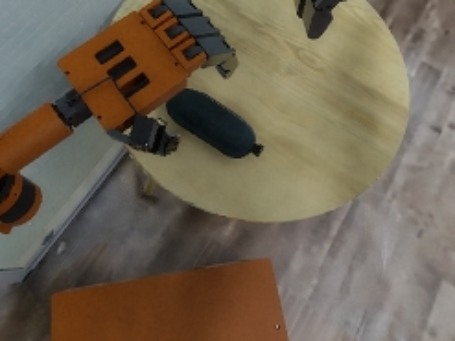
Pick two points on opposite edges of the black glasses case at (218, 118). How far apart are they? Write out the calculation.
Real size: about 6.9 cm
Endpoints: (204, 141), (226, 107)
Apparent size = sqrt((226 - 204)^2 + (141 - 107)^2) = 40 px
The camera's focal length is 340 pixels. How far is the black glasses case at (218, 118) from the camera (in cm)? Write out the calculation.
Depth = focal length * real size / apparent size = 340 * 6.9 / 40 = 58.6 cm
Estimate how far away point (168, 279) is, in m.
0.900
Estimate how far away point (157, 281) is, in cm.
89.7
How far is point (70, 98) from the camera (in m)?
0.419
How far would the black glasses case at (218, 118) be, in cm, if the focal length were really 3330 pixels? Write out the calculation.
Depth = focal length * real size / apparent size = 3330 * 6.9 / 40 = 574.4 cm
